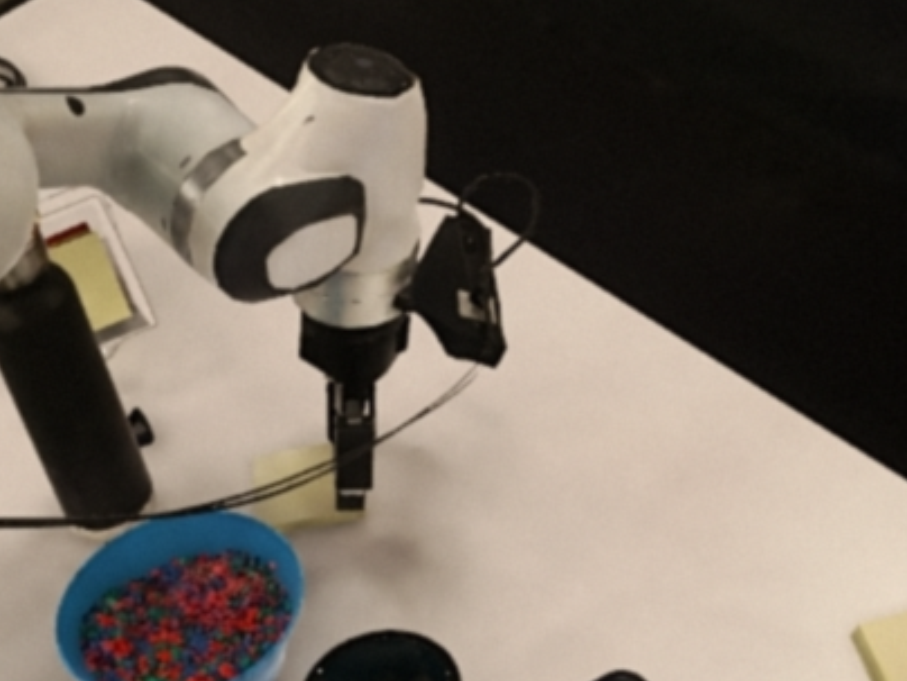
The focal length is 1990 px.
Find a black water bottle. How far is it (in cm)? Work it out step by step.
Location: (52, 349)
Edges: (20, 420), (114, 382)
Span in pixels = √((114 − 20)² + (420 − 382)²) = 101 px
Actual span ≈ 7.3 cm
Depth = focal length × actual span / span in pixels = 1990 × 7.3 / 101 = 143.8 cm
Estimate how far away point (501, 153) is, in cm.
302.9
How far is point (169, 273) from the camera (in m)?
1.728
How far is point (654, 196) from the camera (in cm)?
288.8
